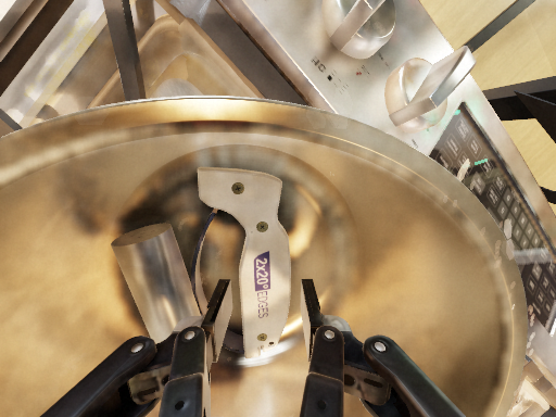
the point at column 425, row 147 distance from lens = 18.4 cm
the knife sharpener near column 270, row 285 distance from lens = 15.0 cm
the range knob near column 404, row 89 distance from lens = 15.5 cm
